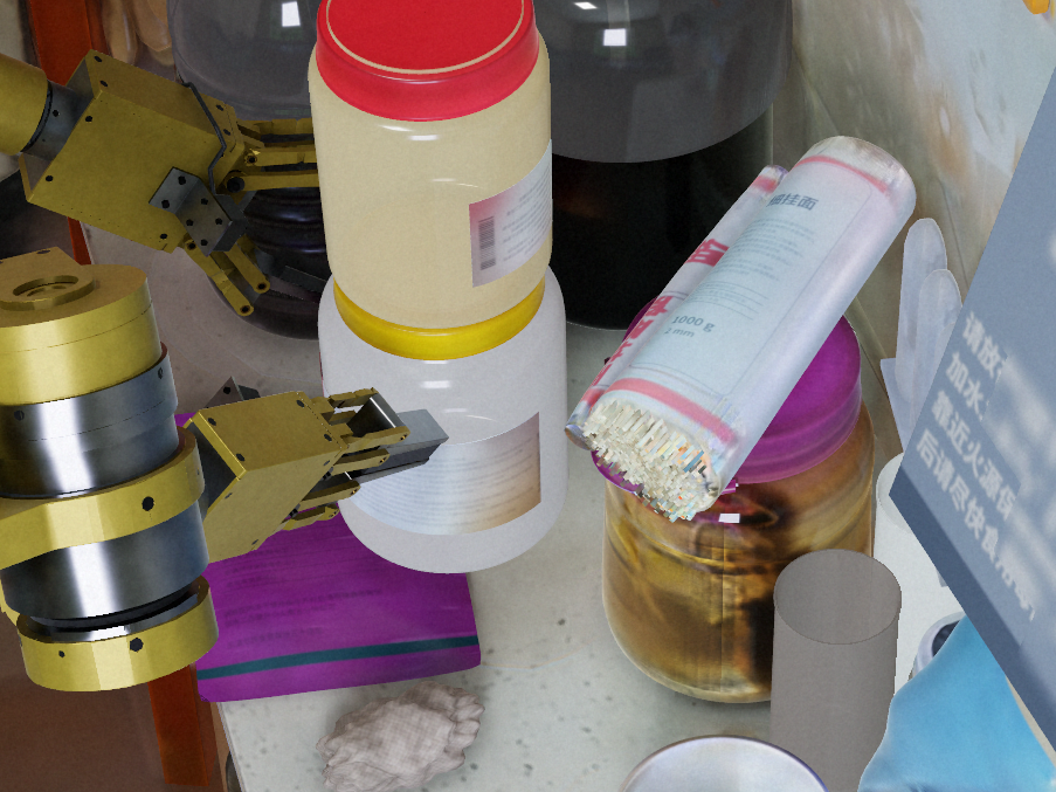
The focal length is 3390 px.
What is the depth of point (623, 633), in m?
1.93
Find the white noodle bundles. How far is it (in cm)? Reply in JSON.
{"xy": [662, 400], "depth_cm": 173.1}
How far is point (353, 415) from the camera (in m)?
1.78
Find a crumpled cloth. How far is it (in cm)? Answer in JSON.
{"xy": [382, 760], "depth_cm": 188.1}
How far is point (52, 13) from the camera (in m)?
2.27
